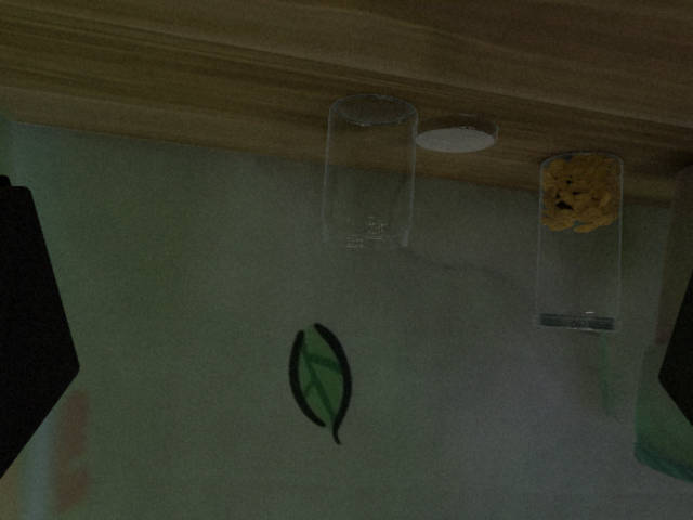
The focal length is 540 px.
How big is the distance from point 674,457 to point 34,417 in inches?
20.71

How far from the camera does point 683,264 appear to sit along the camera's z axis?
19.19 inches

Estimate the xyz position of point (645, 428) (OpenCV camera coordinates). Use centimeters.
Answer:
(27.3, 15.4, 49.4)

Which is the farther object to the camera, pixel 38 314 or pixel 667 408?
pixel 667 408

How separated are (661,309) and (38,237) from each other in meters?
0.56

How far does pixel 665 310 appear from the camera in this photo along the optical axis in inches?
19.91

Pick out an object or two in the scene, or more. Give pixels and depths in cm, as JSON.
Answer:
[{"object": "empty clear jar", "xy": [380, 156], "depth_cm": 38.4}, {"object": "jar lid", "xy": [468, 126], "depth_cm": 41.8}]

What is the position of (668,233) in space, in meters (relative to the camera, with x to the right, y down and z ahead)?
(0.308, -0.025, 0.516)

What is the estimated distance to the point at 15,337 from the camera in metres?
0.06

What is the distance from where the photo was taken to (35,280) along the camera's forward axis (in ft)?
0.21

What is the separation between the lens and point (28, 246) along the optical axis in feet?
0.20

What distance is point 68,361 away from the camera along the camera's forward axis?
7.1cm

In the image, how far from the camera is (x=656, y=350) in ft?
1.64

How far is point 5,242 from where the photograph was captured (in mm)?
58

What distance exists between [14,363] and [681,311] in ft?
0.26

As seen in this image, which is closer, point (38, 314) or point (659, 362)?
point (38, 314)

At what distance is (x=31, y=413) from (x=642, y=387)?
0.55 m
